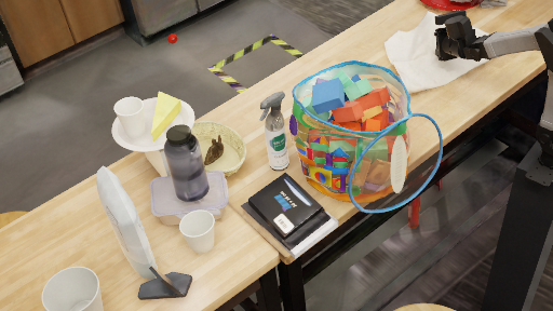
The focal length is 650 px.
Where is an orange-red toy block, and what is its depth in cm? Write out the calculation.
Position in the image: (351, 113)
Edge pixels: (333, 118), (388, 95)
Apparent size = √((388 − 333)² + (118 − 95)²) = 60 px
Physical size ≈ 16.2 cm
Distance = focal length × physical size ÷ apparent size = 650 × 16.2 ÷ 60 = 175.5 cm
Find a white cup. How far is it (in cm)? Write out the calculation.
Position in the image: (127, 120)
Edge pixels: (128, 97), (131, 138)
Apparent size = √((131 − 128)² + (138 − 97)²) = 41 px
Physical size ≈ 11.1 cm
Distance = focal length × physical size ÷ apparent size = 650 × 11.1 ÷ 41 = 176.0 cm
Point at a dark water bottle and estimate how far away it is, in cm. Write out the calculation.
Position in the image: (191, 181)
Edge pixels: (169, 173), (203, 164)
Apparent size = √((203 − 169)² + (173 − 164)²) = 35 px
Physical size ≈ 9.1 cm
Distance = focal length × physical size ÷ apparent size = 650 × 9.1 ÷ 35 = 169.0 cm
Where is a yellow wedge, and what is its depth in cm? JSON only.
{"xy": [163, 107], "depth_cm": 180.3}
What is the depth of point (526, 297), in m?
2.286
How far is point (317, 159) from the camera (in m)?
1.713
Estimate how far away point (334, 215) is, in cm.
173.7
